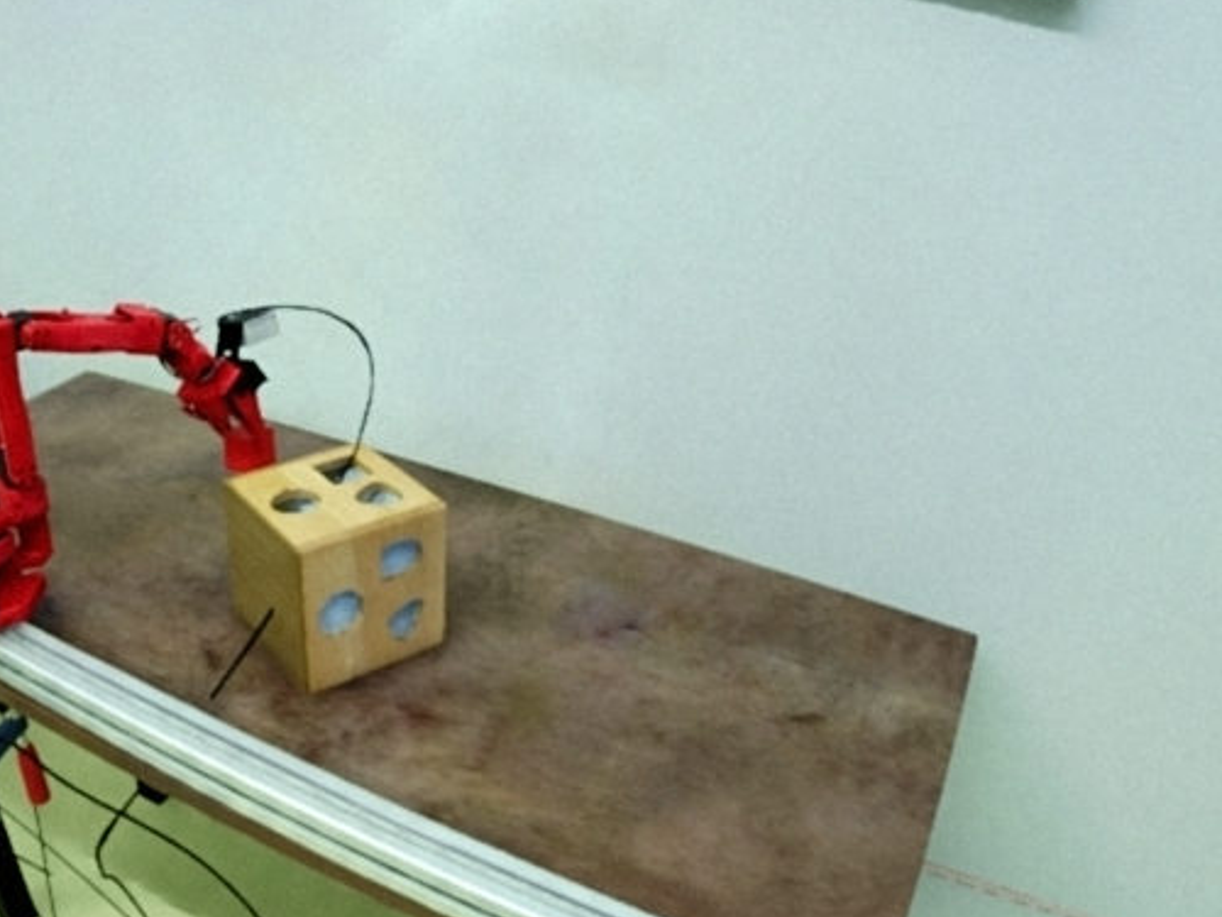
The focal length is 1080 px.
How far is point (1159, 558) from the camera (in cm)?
88.6
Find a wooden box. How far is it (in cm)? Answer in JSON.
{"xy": [350, 553], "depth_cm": 83.0}
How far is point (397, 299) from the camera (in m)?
1.16
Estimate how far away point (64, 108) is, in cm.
125.5
